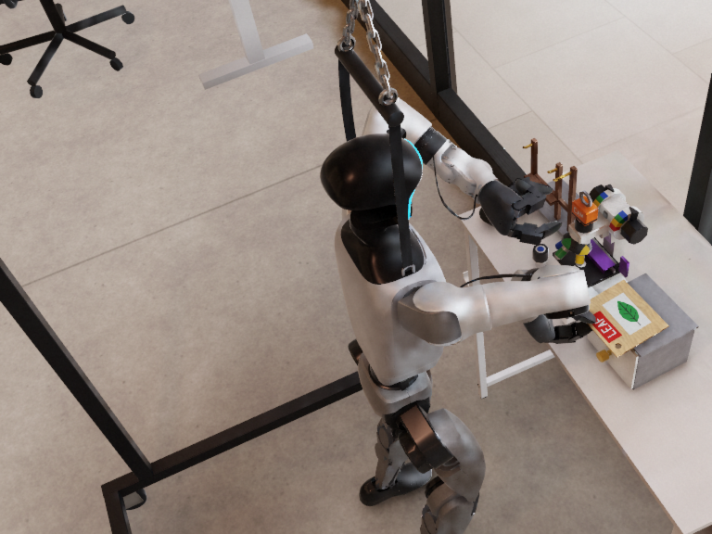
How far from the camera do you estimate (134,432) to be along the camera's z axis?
2.490 m

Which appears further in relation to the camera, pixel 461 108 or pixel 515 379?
pixel 461 108

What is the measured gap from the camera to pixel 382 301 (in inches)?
49.51

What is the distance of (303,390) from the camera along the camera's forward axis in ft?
8.176

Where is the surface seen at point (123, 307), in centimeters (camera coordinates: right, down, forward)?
(-77.7, 13.5, 281.7)

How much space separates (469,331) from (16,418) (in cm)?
186.9

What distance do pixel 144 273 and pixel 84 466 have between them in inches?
28.50

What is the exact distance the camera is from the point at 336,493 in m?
2.264

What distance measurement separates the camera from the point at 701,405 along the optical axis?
1464 mm

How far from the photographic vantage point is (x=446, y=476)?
163.9 cm

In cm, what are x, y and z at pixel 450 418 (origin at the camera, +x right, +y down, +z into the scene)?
(17.5, 28.1, 156.1)

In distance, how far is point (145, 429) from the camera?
2.490m

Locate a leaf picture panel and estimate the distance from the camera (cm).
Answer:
[638,323], 143.2 cm

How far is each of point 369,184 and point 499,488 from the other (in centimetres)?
131.3

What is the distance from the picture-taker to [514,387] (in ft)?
7.833

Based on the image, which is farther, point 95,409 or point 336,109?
point 336,109

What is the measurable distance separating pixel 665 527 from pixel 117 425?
53.70 inches

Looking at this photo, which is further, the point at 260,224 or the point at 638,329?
the point at 260,224
